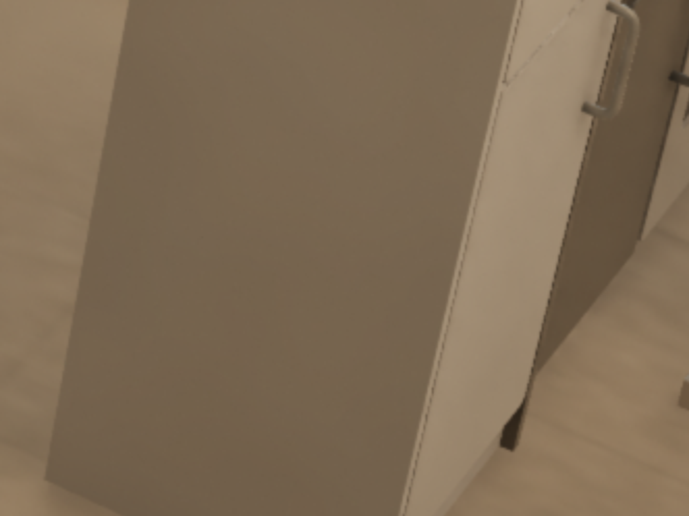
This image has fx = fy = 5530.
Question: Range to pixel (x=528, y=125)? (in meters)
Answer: roughly 4.31m

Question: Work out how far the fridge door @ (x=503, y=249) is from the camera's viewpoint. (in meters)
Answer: roughly 4.40m

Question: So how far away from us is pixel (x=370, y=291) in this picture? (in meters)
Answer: roughly 4.34m

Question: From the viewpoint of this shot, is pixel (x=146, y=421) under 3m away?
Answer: no

